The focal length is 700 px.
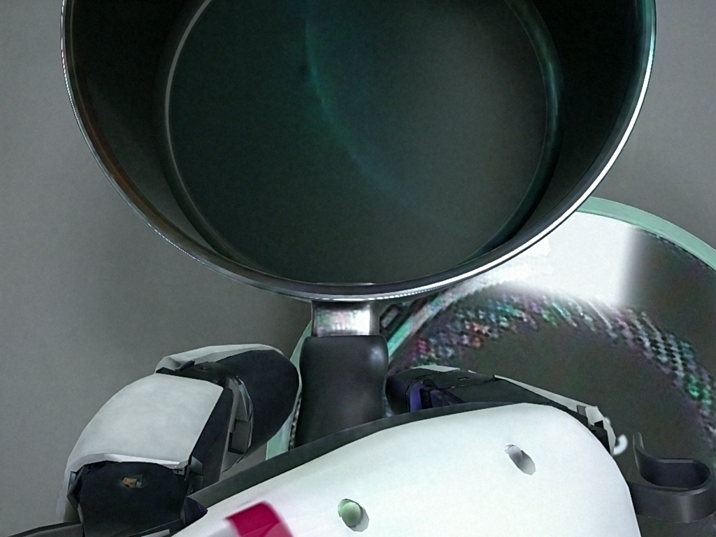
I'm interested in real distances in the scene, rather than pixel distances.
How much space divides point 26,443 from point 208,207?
19.5 cm

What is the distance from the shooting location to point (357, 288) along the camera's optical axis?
0.700ft

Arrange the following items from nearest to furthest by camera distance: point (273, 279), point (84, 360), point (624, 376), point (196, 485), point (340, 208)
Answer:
1. point (196, 485)
2. point (273, 279)
3. point (340, 208)
4. point (624, 376)
5. point (84, 360)

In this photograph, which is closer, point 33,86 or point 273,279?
point 273,279

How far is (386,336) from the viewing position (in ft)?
1.08

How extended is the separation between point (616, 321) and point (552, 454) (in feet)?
0.77

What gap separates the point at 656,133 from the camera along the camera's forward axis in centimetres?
41.6

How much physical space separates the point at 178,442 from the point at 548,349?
22.4cm

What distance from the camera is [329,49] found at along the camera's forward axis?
312 millimetres

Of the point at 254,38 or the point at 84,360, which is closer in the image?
the point at 254,38

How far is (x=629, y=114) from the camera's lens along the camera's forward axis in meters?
0.22

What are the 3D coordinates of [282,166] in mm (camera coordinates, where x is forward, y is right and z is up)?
(303, -33, 44)

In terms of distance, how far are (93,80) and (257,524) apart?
188 millimetres

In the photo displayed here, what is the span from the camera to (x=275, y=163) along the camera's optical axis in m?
0.30

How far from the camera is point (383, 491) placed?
101 mm

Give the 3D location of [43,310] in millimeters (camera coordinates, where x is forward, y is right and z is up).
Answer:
(401, -179, -24)

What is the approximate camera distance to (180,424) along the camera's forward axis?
0.15 meters

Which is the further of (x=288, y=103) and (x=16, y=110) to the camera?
(x=16, y=110)

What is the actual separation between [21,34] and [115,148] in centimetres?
24.8

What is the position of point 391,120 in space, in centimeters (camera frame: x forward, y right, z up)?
(30.6, 1.4, 6.4)

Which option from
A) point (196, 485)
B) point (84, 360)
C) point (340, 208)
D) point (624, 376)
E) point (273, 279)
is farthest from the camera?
point (84, 360)

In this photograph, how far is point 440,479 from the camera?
10.4 cm

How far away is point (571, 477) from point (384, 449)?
1.18 inches
